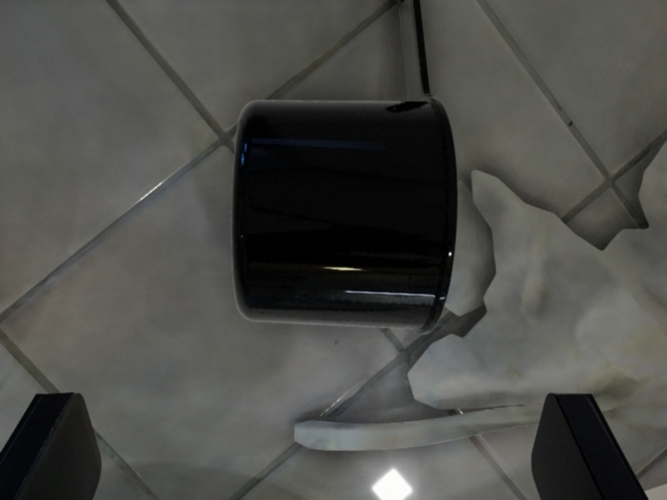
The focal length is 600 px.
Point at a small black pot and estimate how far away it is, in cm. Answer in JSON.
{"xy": [303, 240], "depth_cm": 16.0}
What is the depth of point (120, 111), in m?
0.220
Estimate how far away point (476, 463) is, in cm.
25.0
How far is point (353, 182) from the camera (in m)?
0.160
